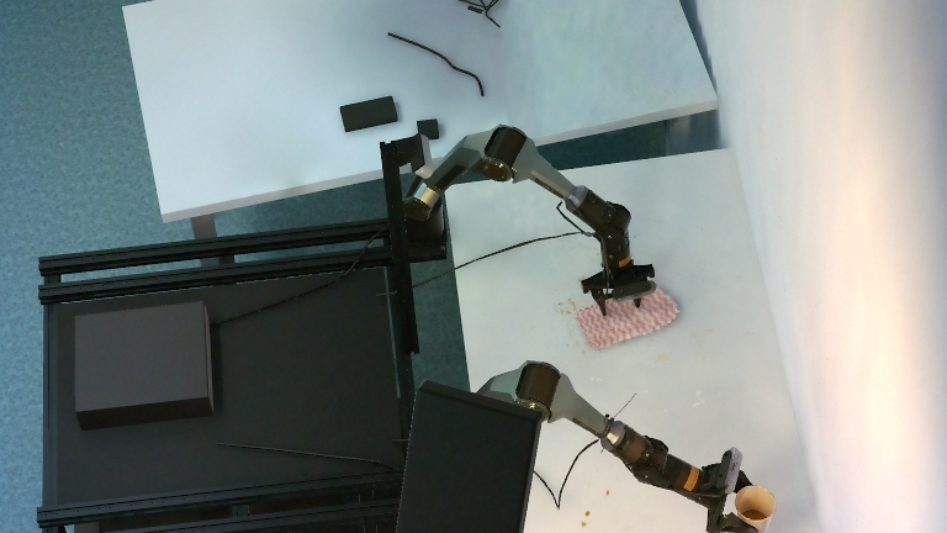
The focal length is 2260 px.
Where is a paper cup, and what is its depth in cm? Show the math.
Location: (762, 508)
Opposite edges: (735, 499), (773, 514)
Apparent span = √((773 - 735)² + (514 - 499)²) = 41 px
True span ≈ 7.4 cm
Distance = focal length × true span / apparent span = 2260 × 7.4 / 41 = 407.9 cm
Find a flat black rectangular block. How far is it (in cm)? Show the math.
Location: (352, 117)
Opposite edges: (341, 119), (395, 108)
Apparent span = √((395 - 341)² + (119 - 108)²) = 55 px
True span ≈ 11.7 cm
Distance = focal length × true span / apparent span = 2260 × 11.7 / 55 = 480.8 cm
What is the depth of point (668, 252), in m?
4.567
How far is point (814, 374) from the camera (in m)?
4.045
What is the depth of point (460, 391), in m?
3.114
